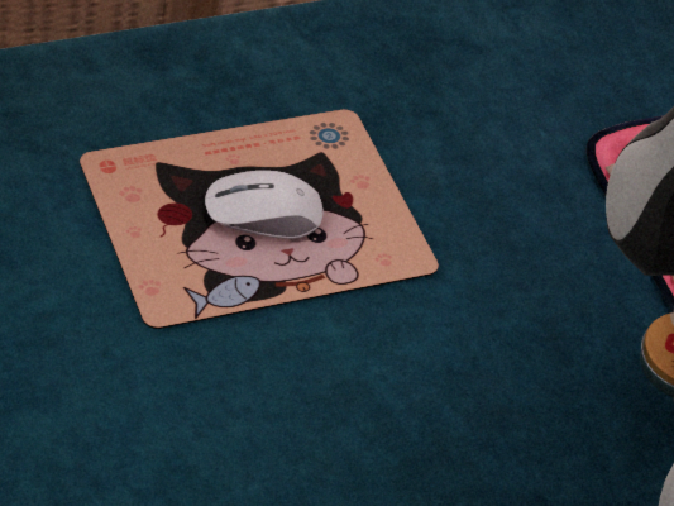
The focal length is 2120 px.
Any idea how far the round tin located at x=649, y=376 is from pixel x=339, y=500? Answer in a sentence. The distance separating the round tin located at x=649, y=376 and pixel x=339, y=500 is roughly 0.9 feet.
Taking 8 feet as the threshold, is pixel x=326, y=232 beyond it from the camera? Answer yes or no. no
Check: pixel x=339, y=500 nearer than 7 feet to camera? Answer yes or no. yes
From where this photo was taken, how far away is pixel x=428, y=266? Answer in a sentence. In this image, the depth of pixel x=428, y=266 is roughly 5.8 feet.
How far does the round tin located at x=649, y=376 lie from the point of view of this shot? Answer in a sentence. The scene depth at the round tin located at x=649, y=376 is 5.4 feet.
what is distance of pixel x=42, y=180 to the camera
Answer in a sentence. Pixel x=42, y=180 is at a depth of 5.8 feet.
In this picture, how far from the camera is the cartoon mousepad located at x=344, y=172? Answer in a sentence. The range from the camera to the cartoon mousepad located at x=344, y=172 is 6.0 feet.
What's the camera's distance to the white mouse located at x=271, y=214? Answer in a sentence. The white mouse located at x=271, y=214 sits 5.7 feet from the camera.
